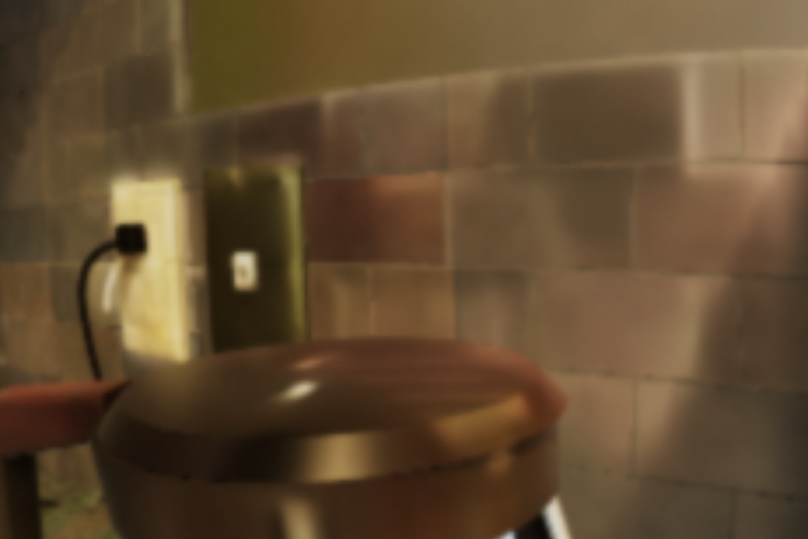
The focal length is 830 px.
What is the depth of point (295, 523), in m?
0.166
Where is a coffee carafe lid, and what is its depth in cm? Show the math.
Position in the image: (470, 390)
Edges: (102, 426), (566, 393)
Apparent size = √((566 - 102)² + (426 - 393)²) = 465 px
True size ≈ 11.8 cm
Distance = focal length × true size / apparent size = 830 × 11.8 / 465 = 21.1 cm
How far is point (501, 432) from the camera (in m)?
0.185
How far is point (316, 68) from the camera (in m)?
0.453
